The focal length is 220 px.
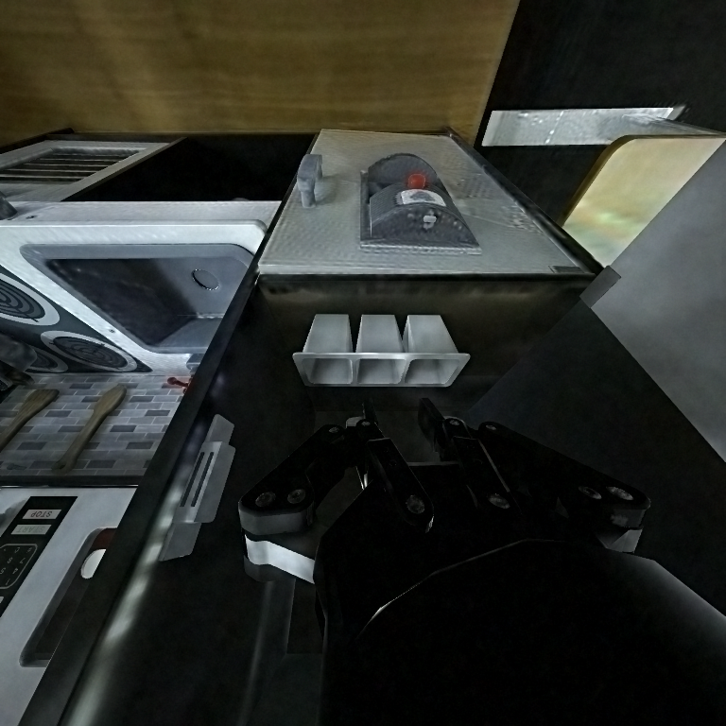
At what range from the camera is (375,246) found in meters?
0.194

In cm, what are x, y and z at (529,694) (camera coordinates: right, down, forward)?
(1.7, 3.4, 2.2)

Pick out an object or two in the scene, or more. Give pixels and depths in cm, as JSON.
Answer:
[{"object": "wooden spoon", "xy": [107, 404], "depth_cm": 40.0}, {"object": "fridge door", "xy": [390, 181], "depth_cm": 29.4}, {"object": "wooden spatula", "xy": [37, 397], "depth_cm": 40.9}, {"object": "sink basin", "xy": [149, 307], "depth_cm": 35.6}, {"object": "three-compartment container", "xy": [382, 362], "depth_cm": 21.1}]

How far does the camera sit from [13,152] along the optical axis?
41.7 cm

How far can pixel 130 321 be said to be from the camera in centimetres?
33.1

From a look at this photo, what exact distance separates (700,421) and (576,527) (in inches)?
5.20

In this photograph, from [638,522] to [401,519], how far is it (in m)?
0.078

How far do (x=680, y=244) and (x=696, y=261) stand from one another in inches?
0.54

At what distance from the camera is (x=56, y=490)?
0.225 metres

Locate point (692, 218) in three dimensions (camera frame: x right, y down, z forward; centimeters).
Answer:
(17.8, -7.8, 11.8)

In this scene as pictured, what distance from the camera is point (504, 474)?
11.4 cm

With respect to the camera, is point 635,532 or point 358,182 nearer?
point 635,532

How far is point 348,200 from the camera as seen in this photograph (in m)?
0.255

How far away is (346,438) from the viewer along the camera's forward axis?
115mm

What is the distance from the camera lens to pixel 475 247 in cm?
20.0

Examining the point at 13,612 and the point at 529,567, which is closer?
the point at 529,567

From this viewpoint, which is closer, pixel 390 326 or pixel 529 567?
pixel 529 567

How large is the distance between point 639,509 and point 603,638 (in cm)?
7.8
